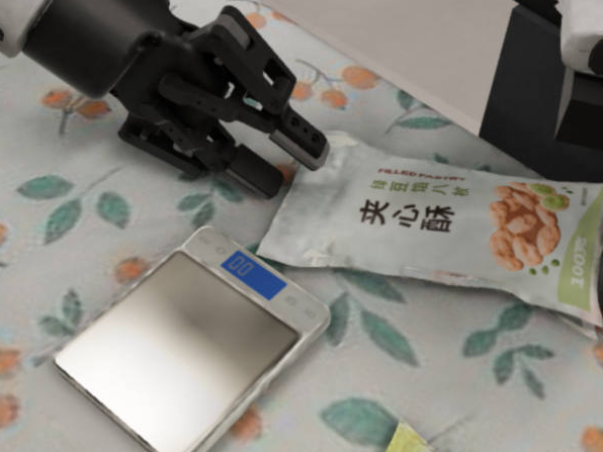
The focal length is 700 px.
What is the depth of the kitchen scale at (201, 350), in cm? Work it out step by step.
Actual size ~ 12.6 cm
Edge pixels: (112, 421), (265, 263)
Size in the image = sqrt((265 - 112)**2 + (421 - 263)**2) = 220 px
Depth = focal length * actual size / size in the image = 700 * 12.6 / 220 = 40.1 cm
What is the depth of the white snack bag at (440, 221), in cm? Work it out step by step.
Actual size ~ 20.1 cm
Edge pixels: (291, 185), (599, 261)
Size in the image = sqrt((599 - 291)**2 + (261 - 185)**2) = 317 px
Depth = focal length * actual size / size in the image = 700 * 20.1 / 317 = 44.4 cm
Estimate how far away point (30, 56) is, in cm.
37.5
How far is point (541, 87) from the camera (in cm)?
62.9
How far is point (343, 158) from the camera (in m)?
0.477
